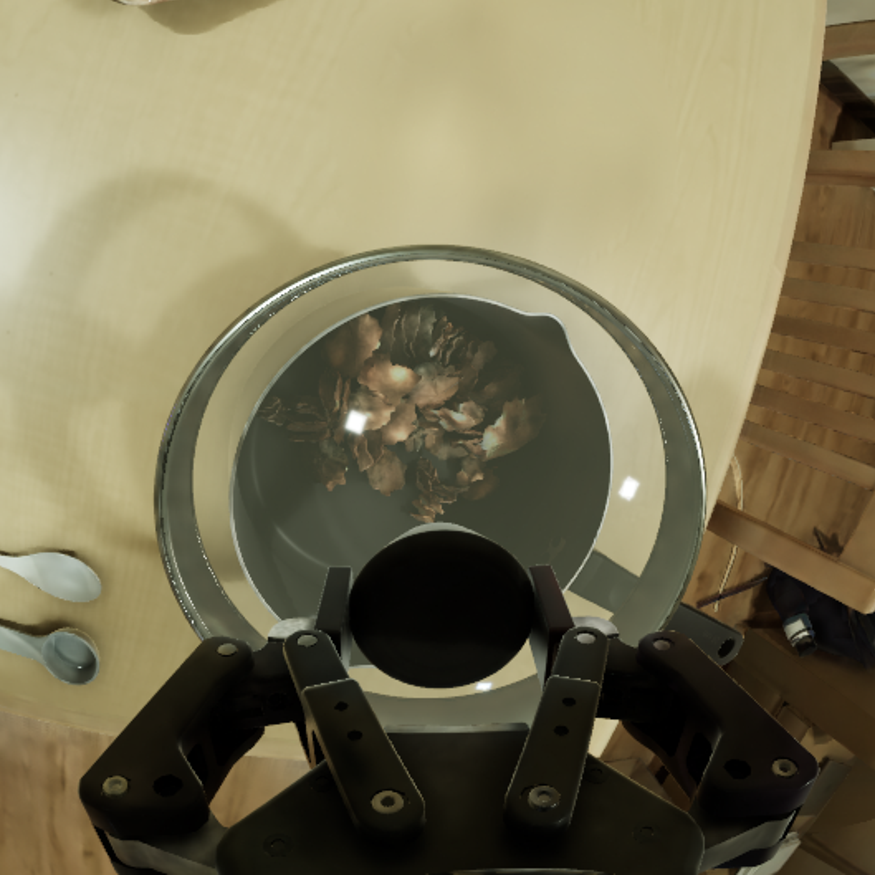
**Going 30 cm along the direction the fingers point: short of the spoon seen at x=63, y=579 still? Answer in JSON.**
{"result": false}

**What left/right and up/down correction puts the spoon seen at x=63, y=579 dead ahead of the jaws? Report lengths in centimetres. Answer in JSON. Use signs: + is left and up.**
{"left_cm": 23, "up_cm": -9}

